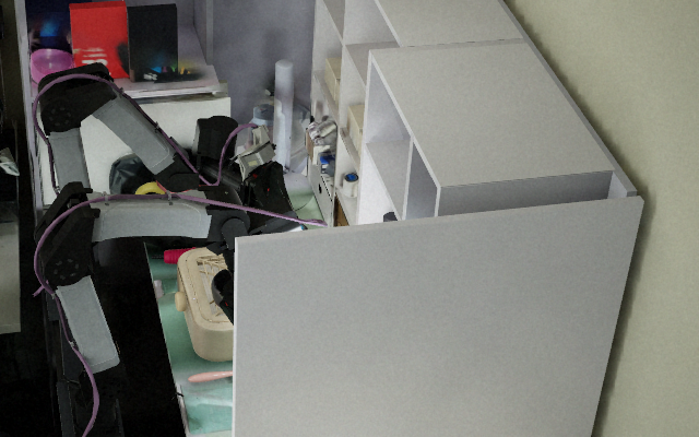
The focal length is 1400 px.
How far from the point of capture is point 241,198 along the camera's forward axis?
246.9 cm

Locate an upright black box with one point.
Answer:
(156, 49)

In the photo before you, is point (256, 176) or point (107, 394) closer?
point (107, 394)

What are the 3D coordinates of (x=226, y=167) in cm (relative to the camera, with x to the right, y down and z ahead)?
(-21.9, -9.0, 249.3)

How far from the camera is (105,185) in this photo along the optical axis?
2803 millimetres

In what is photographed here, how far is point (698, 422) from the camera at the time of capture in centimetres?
180.0

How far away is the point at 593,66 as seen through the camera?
200.8 cm

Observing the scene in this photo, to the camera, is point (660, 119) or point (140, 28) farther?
point (140, 28)

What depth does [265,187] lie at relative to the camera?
8.181 feet

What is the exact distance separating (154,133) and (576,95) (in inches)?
29.99

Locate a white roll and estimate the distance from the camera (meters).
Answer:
(279, 129), 2.859 meters

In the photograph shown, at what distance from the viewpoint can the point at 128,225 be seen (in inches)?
80.18

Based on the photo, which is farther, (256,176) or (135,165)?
(135,165)

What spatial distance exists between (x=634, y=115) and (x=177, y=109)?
1.12 metres

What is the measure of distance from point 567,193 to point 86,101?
86.5 cm

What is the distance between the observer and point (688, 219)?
1.77m

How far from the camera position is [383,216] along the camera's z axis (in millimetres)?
2241

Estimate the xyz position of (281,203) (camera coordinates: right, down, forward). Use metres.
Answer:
(-0.105, -0.023, 2.154)

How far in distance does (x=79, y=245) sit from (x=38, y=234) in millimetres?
88
